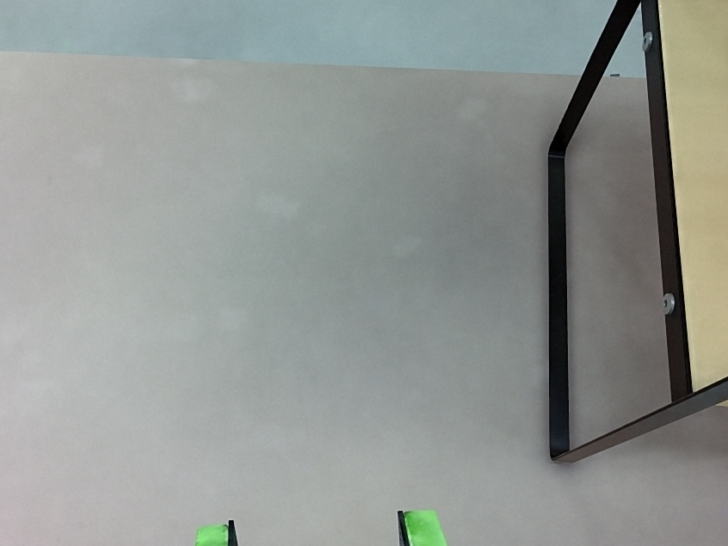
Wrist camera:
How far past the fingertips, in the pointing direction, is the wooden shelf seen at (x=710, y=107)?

Roughly 16 centimetres.

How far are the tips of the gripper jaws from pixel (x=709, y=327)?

18 centimetres.

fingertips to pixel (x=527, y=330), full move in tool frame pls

Move 14 centimetres to the right, 4 centimetres down and 26 centimetres forward.

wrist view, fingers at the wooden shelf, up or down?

Up in the wrist-cam view.

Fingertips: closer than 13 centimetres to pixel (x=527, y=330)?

no

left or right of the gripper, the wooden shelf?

I'm going with right.

